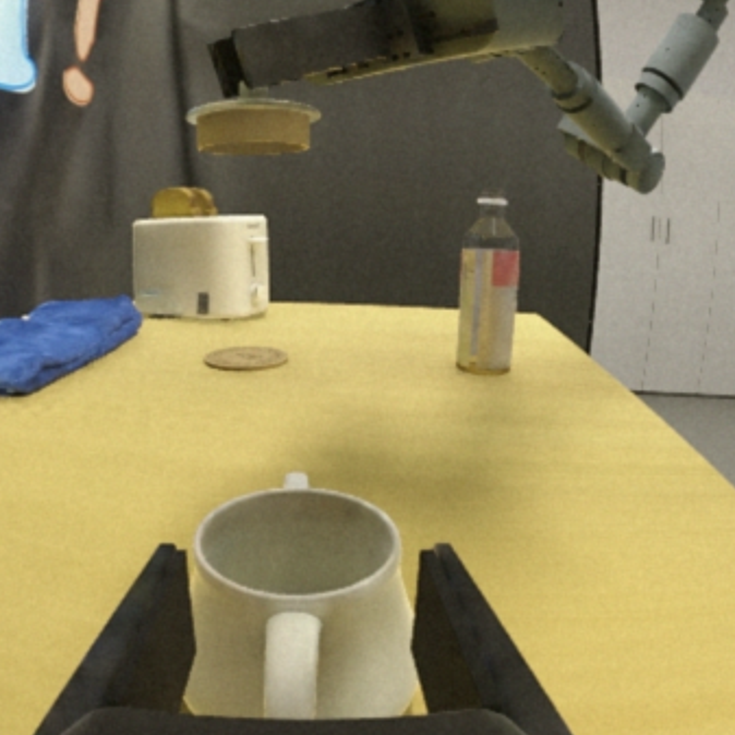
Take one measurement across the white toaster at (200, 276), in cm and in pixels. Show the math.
Actual span ≈ 15.7 cm
Edge pixels: (200, 218), (200, 317)
Span in the image = 317 - 218 = 99 px
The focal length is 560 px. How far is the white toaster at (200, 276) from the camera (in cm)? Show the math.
Distance = focal length * actual span / span in the image = 560 * 15.7 / 99 = 88.8 cm
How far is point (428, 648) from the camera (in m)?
0.10
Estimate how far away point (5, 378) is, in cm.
49.2
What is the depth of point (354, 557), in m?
0.20
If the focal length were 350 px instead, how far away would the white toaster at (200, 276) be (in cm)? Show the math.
Distance = focal length * actual span / span in the image = 350 * 15.7 / 99 = 55.5 cm
